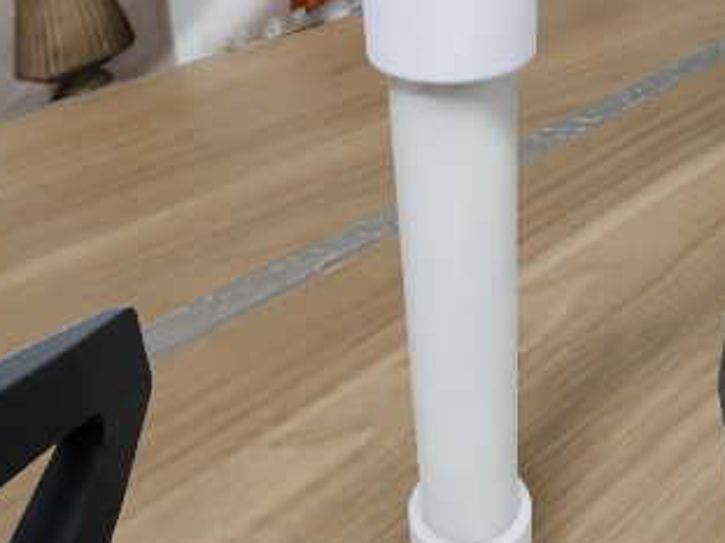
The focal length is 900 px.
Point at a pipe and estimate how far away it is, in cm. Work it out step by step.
Position in the image: (479, 432)
Edges: (410, 354), (517, 350)
Apparent size = √((517 - 410)² + (354 - 350)²) = 107 px
Real size ≈ 2.5 cm
Depth = focal length · real size / apparent size = 900 · 2.5 / 107 = 21.0 cm
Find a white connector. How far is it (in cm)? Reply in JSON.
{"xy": [420, 19], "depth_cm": 15.8}
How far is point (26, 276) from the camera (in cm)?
41.2
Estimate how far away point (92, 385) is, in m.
0.11
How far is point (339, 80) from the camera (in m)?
0.60
